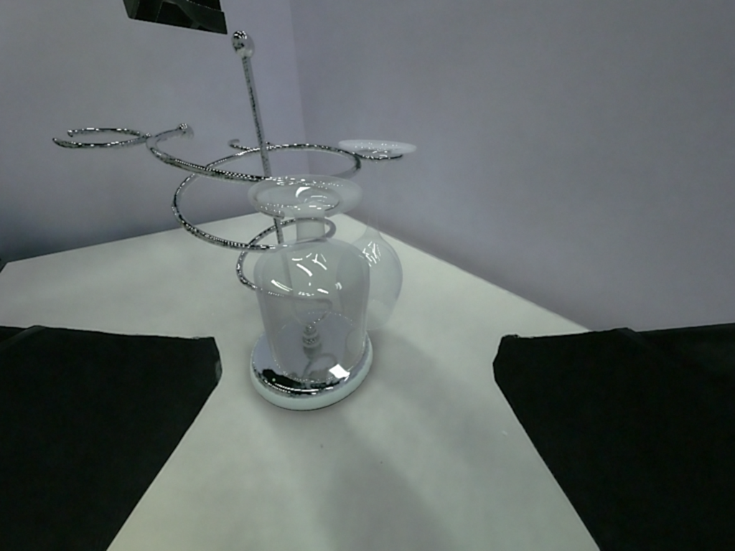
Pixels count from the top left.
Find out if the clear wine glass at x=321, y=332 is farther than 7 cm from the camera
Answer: yep
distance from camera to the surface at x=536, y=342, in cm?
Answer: Estimated at 6.3 cm.
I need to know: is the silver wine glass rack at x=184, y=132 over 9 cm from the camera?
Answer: yep
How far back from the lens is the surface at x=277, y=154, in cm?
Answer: 83.1 cm, roughly.
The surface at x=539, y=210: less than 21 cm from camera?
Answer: nope
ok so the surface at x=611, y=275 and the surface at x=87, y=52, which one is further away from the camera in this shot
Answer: Looks like the surface at x=87, y=52.
